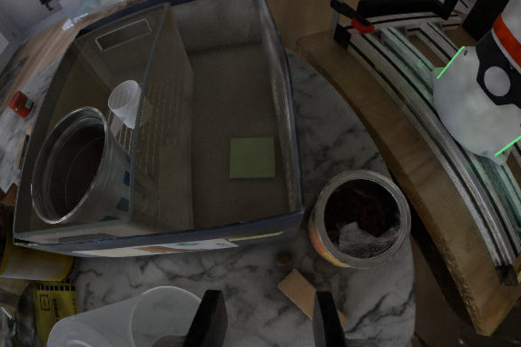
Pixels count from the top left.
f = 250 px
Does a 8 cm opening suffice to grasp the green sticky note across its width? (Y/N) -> Y
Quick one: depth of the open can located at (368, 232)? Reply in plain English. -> Roughly 23.3 cm.
